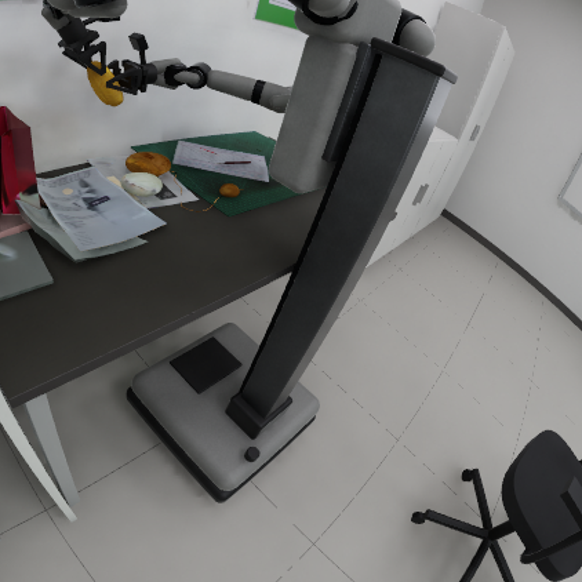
Operator: which one closer to camera, the grey-green flat sheet at (43,222) or the surface at (199,128)?
Robot: grey-green flat sheet at (43,222)
Operator: Which is the far one, the printed grey sheet at (105,219) or the green cutting mat at (247,202)?
Robot: green cutting mat
Operator: Which is at a greater distance from the camera, the surface at (432,349) or the surface at (280,62)?
Robot: surface at (432,349)
Operator: What's the camera depth reading for the surface at (75,399), in millimetres? Leave out the unit.
Robot: 1138
Operator: I need to know if the surface at (25,377) is closer than 300 mm to the camera. (yes/no)
Robot: No.
Operator: What distance separates the surface at (359,448) from the camera, in millimetres? Leave out the unit.
Robot: 1415
Operator: The printed grey sheet at (105,219) is how far from the green cutting mat at (247,202), in millimetres? Leave out the unit.
Robot: 386
